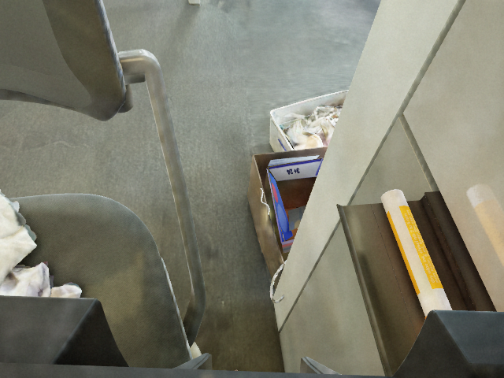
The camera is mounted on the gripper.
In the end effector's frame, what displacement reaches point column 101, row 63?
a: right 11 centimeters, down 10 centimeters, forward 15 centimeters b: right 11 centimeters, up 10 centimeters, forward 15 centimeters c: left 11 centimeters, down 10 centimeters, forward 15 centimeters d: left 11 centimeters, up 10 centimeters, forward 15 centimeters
d

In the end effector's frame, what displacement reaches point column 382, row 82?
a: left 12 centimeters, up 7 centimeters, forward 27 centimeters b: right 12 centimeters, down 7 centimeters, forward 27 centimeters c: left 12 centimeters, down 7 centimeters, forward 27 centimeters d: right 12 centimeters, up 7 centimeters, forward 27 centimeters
d

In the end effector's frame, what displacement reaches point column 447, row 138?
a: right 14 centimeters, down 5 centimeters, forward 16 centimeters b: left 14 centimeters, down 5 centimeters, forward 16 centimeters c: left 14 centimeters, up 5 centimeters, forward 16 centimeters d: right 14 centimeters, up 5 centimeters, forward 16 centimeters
d

